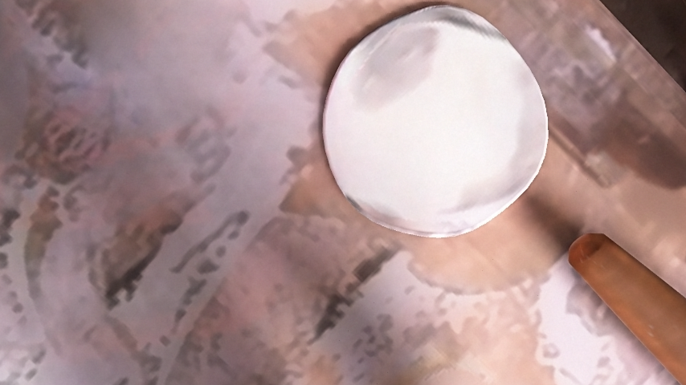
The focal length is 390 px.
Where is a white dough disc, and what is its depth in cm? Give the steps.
Position in the image: (394, 110)
Opposite edges: (340, 188), (523, 60)
Size in the image = √((523 − 340)² + (188 − 60)²) = 223 px
Actual size ≈ 6.9 cm
Depth = focal length × actual size / size in the image = 390 × 6.9 / 223 = 12.1 cm
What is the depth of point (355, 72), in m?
0.121
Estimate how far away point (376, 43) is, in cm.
12.0
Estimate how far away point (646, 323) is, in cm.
11.1
